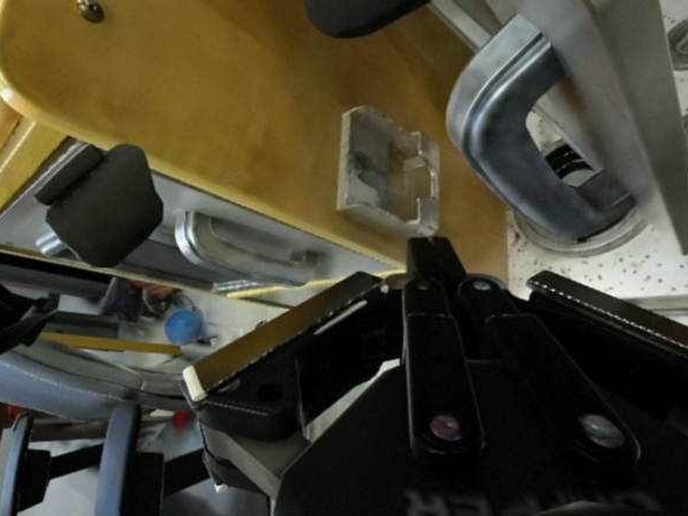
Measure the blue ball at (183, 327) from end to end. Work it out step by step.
Real span ≈ 15.9 cm
Opposite edges: (164, 327), (202, 327)
Apparent span = 202 - 164 = 38 px
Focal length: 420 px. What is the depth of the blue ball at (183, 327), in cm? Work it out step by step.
Depth = focal length × real span / apparent span = 420 × 15.9 / 38 = 175.7 cm
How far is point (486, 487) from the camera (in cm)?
6.9
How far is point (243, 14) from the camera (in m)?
0.23
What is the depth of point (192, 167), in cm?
19.6
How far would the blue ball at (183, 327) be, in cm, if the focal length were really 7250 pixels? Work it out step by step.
Depth = focal length × real span / apparent span = 7250 × 15.9 / 38 = 3033.6 cm
